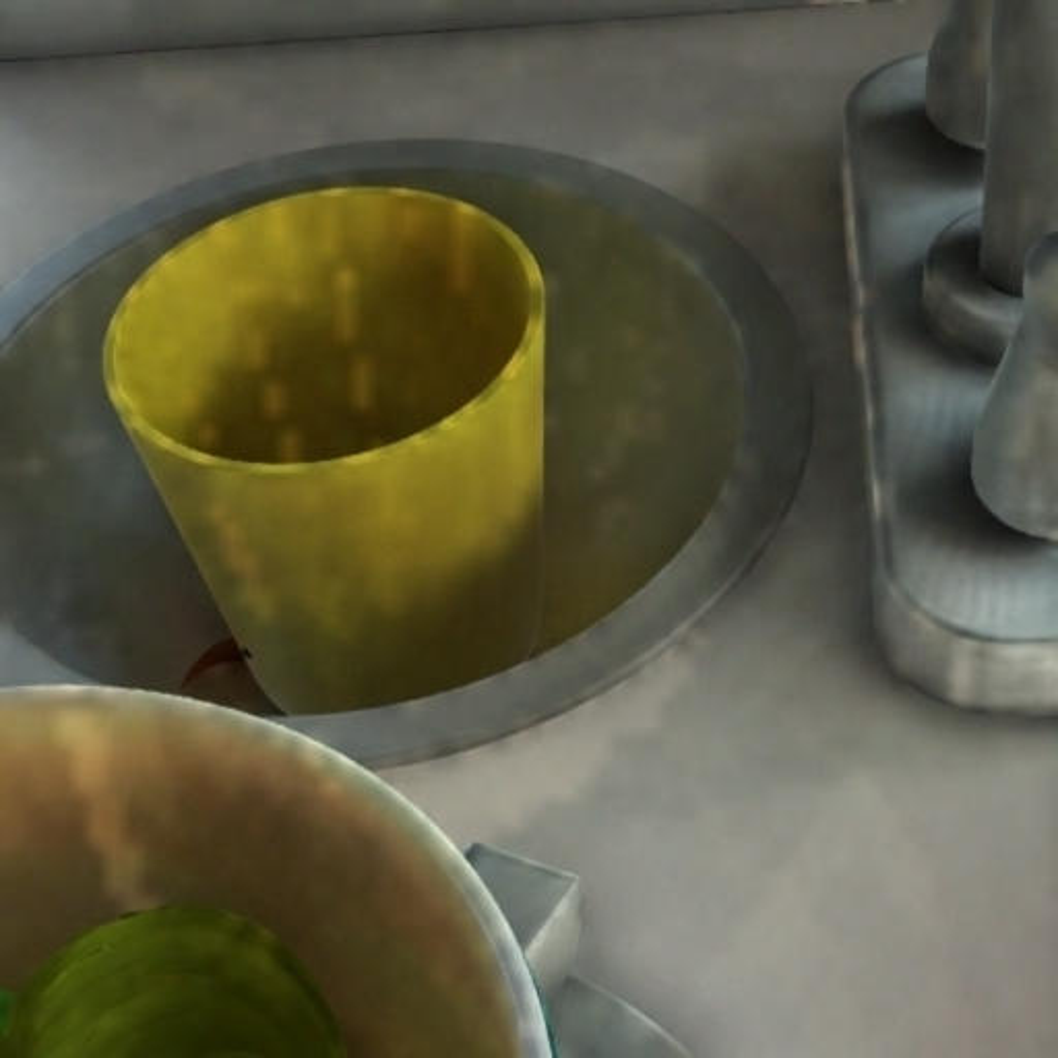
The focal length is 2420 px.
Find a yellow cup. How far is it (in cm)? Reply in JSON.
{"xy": [348, 385], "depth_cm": 46.9}
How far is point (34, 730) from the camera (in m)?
0.276
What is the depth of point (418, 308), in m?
0.456
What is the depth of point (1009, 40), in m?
0.368
